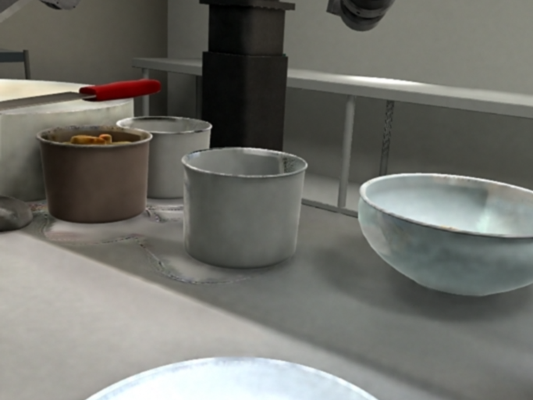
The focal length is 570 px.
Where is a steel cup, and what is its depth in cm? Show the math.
Location: (234, 223)
Edges: (183, 208), (300, 208)
Size in the image = 300 - 183 = 117 px
Real size: about 11.1 cm
Depth = focal length * real size / size in the image = 570 * 11.1 / 117 = 54.1 cm
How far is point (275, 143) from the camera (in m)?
1.268
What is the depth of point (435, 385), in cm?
37.6
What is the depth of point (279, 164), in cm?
60.8
